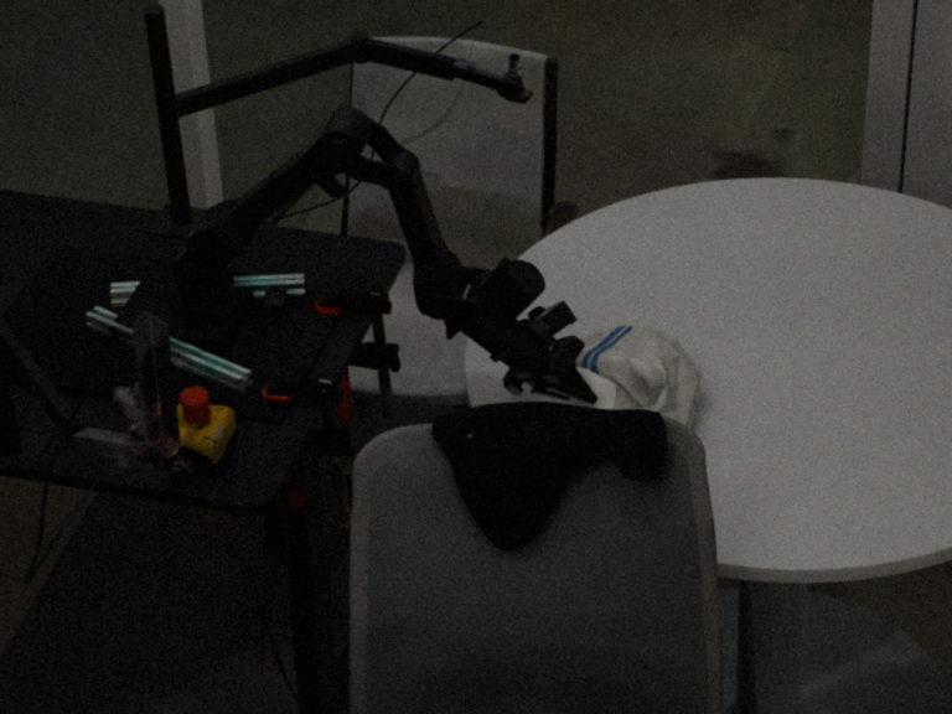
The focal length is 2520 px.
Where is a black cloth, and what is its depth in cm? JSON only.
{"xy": [500, 466], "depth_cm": 299.3}
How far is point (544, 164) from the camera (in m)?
4.146
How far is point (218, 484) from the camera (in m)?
3.147
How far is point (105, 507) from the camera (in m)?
4.435
